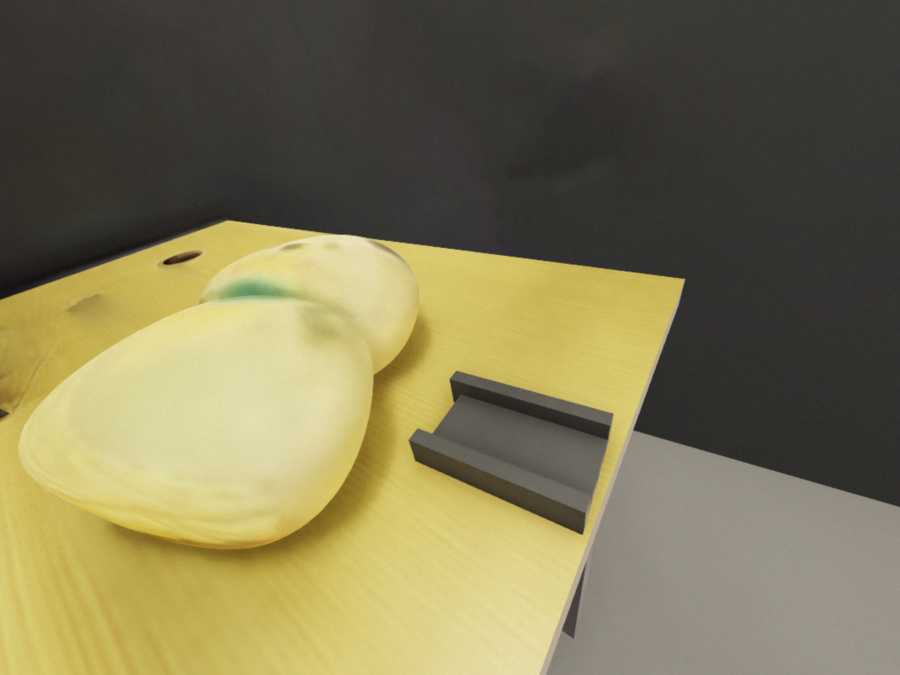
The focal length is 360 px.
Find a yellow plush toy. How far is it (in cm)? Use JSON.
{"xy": [162, 417], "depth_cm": 11.5}
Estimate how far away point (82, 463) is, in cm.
11.7
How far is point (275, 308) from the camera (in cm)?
16.5
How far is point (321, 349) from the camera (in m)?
0.15
